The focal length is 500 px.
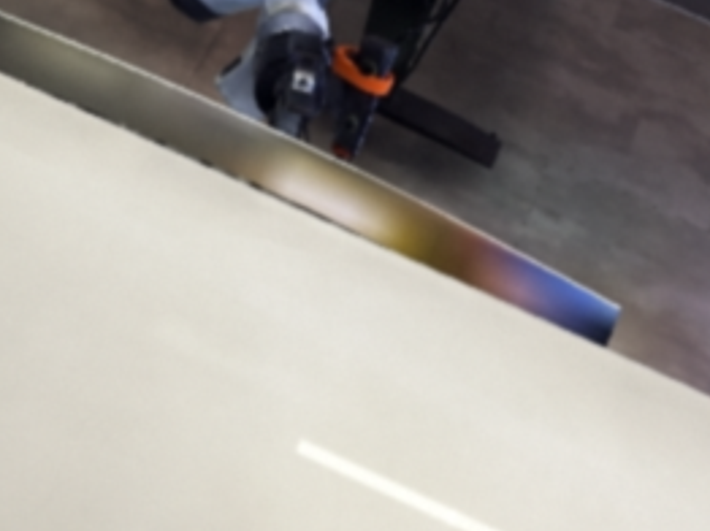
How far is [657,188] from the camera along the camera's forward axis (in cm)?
138.2

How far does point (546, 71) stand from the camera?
1.420m

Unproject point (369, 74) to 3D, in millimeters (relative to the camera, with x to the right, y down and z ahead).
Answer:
(13, -197, 541)

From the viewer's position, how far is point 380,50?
53.7 centimetres

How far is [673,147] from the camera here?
1.417 meters

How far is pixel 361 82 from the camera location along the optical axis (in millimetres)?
549

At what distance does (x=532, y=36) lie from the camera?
1.440 metres

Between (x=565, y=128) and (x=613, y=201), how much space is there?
229 mm

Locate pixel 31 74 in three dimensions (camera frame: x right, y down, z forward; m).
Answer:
(-0.250, -0.145, 0.380)

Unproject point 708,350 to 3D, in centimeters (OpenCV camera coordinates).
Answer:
(86.8, 21.8, 129.6)

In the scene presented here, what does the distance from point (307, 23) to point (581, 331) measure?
1.372 feet

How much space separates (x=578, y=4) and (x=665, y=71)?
0.302 metres

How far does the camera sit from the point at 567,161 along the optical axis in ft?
4.481

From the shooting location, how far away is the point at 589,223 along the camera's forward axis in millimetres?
1333

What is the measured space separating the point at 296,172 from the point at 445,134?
0.842 m

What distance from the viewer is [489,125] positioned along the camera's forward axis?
1359 mm

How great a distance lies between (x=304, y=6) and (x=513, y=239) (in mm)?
878
